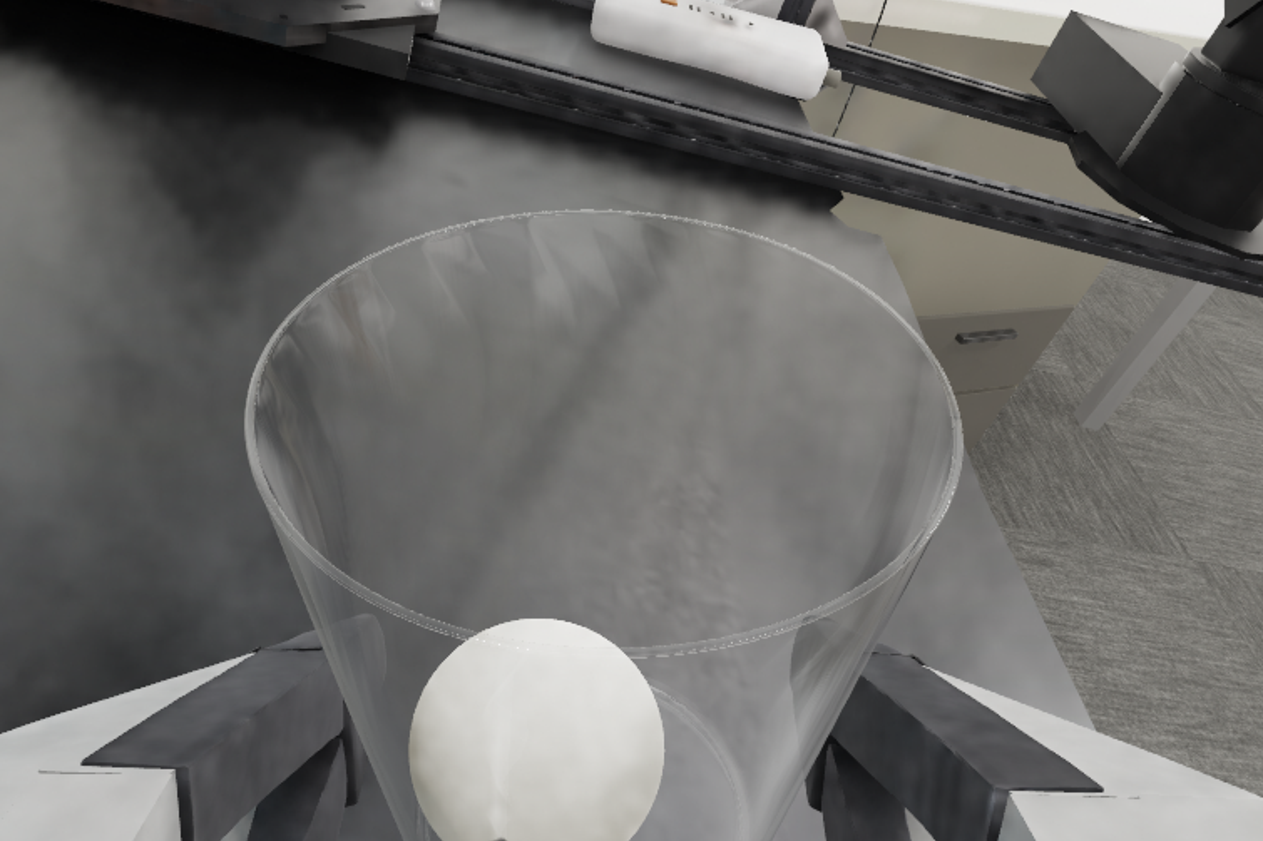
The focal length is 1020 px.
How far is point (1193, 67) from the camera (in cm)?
58.2
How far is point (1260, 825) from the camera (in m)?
0.088
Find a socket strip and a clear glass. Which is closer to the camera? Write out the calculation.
Socket strip: pixel (748, 42), depth ~ 59.1 cm
Clear glass: pixel (755, 470), depth ~ 15.0 cm
Comparison: 15.0 < 59.1
Closer: clear glass
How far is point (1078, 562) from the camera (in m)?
1.642
